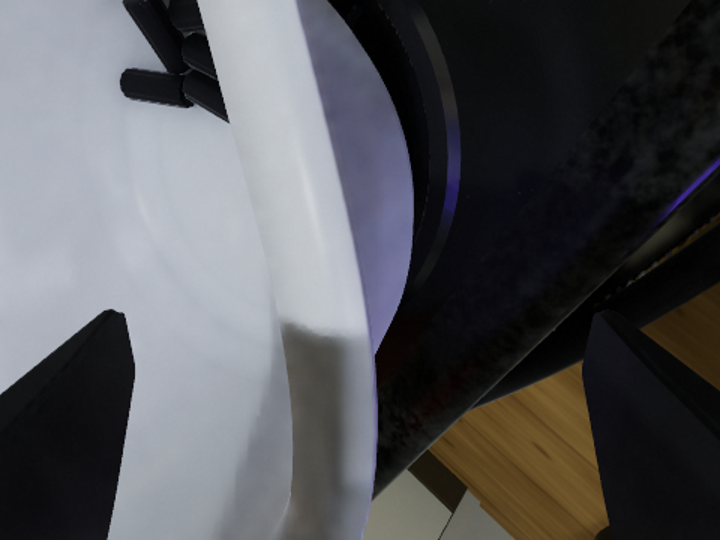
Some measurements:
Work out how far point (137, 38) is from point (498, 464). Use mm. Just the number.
1400

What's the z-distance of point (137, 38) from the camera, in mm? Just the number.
254

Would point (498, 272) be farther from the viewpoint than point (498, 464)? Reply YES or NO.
NO

